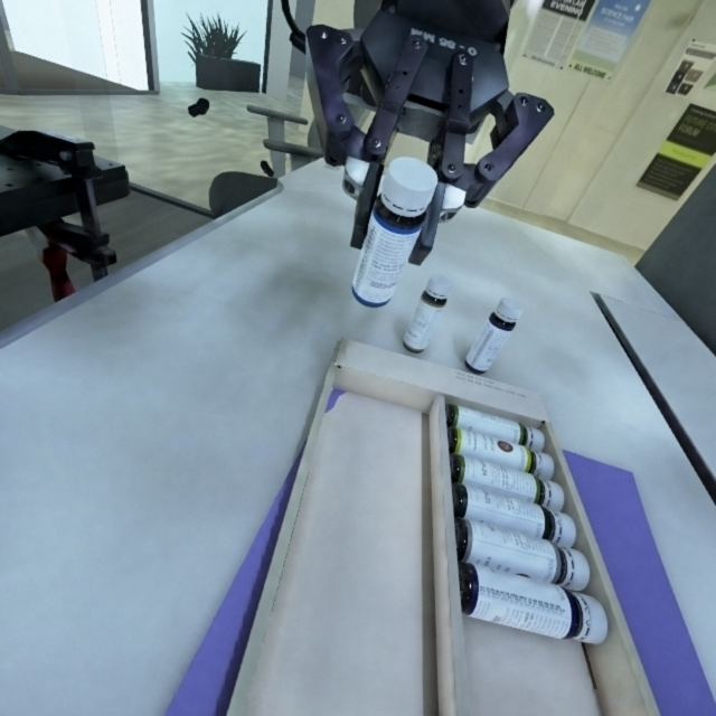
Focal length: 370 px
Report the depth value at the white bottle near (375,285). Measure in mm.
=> 194
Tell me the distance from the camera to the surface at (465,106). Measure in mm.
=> 183
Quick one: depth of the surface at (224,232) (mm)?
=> 471
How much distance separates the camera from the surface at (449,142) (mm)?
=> 184
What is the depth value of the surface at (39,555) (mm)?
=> 174
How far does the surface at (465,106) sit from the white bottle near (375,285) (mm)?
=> 98
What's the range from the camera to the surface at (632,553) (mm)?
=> 254
